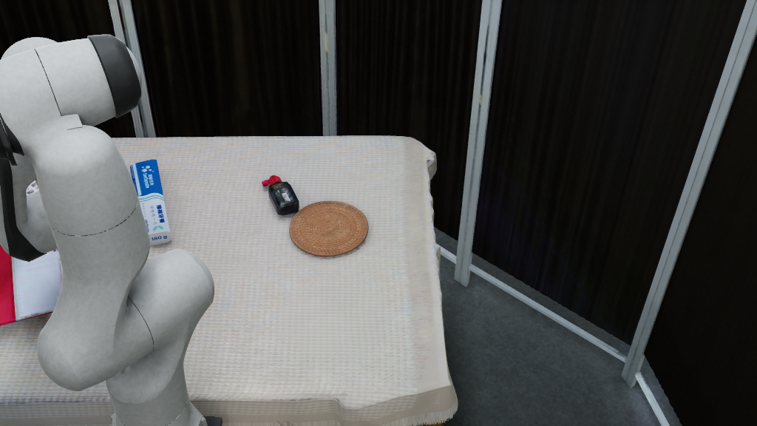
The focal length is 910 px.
Operator: need width of the brown round woven coaster located at (332, 222)
Robot: 0.16 meters.
Operator: I want to know how far the small black bottle located at (282, 195) is from the camera.
Robot: 1.88 meters.
Operator: How much distance lies between the small black bottle located at (282, 195) and the brown round woven coaster located at (332, 222), point to point?
Robot: 0.12 meters.
